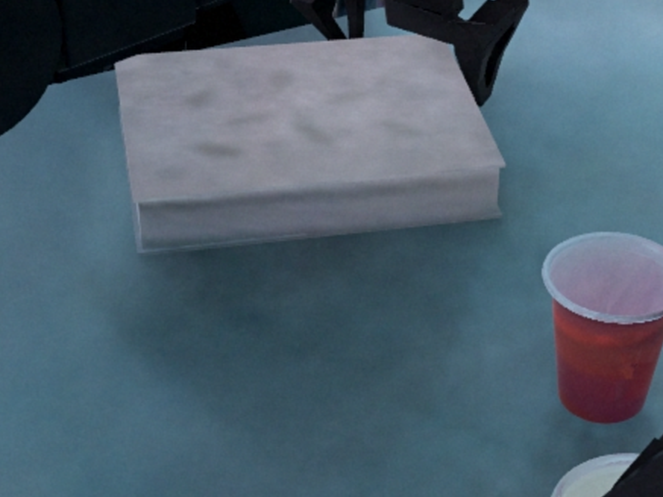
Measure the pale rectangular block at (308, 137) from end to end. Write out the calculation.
Physical size: about 21.9 cm
Opposite edges: (124, 156), (483, 119)
Size in pixels = sqrt((483 - 124)^2 + (156 - 119)^2) = 361 px
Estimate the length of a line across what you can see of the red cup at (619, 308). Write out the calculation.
Physical size: about 9.6 cm
Opposite edges: (609, 232), (634, 414)
Size in pixels = sqrt((634 - 609)^2 + (414 - 232)^2) = 184 px
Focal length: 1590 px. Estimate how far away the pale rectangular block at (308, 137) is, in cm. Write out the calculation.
Depth = focal length * physical size / size in pixels = 1590 * 21.9 / 361 = 96.5 cm
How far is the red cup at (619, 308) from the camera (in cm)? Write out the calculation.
Depth = focal length * physical size / size in pixels = 1590 * 9.6 / 184 = 83.0 cm
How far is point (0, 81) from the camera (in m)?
0.76
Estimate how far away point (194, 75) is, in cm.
101.9
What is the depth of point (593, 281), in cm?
84.0
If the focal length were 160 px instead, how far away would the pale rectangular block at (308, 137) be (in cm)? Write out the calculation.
Depth = focal length * physical size / size in pixels = 160 * 21.9 / 361 = 9.7 cm
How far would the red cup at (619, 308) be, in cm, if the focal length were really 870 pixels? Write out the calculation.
Depth = focal length * physical size / size in pixels = 870 * 9.6 / 184 = 45.4 cm
